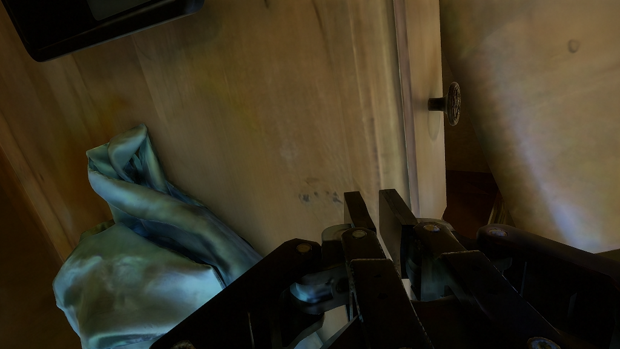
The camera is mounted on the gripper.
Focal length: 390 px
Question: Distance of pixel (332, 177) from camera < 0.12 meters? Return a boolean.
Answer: false

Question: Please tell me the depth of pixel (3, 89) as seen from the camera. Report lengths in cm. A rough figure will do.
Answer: 43 centimeters

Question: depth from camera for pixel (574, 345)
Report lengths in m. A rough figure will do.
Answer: 0.08 meters

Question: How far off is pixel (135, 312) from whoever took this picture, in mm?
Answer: 271 millimeters

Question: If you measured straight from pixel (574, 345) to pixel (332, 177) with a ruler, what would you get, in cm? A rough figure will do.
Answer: 18 centimeters

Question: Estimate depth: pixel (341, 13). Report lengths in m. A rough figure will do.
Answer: 0.20 meters

